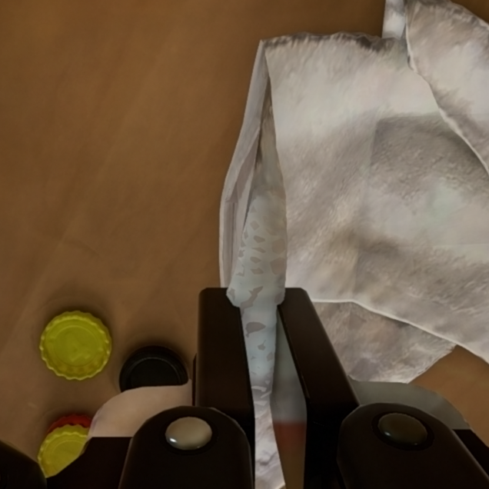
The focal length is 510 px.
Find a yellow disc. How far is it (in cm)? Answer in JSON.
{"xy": [72, 351], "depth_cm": 23.2}
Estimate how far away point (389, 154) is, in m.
0.198
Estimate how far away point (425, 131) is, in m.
0.198
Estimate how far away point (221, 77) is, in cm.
21.0
